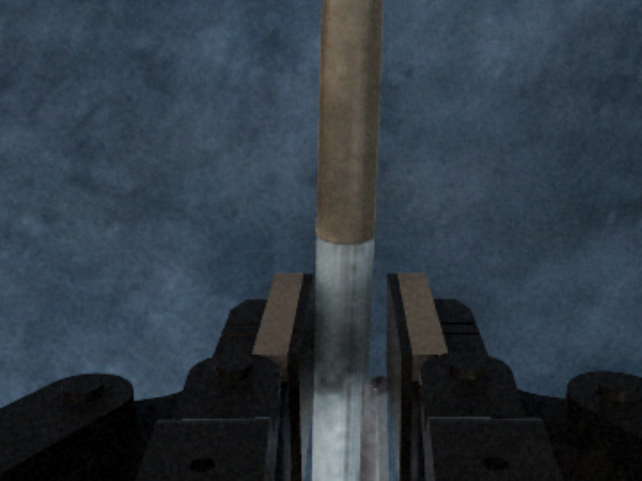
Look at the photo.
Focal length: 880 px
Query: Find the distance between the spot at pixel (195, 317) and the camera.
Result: around 20.1 centimeters
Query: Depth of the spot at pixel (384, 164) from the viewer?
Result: around 18.8 centimeters
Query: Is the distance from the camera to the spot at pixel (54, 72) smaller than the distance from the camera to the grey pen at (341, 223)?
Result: no
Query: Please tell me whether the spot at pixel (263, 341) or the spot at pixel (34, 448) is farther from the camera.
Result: the spot at pixel (263, 341)
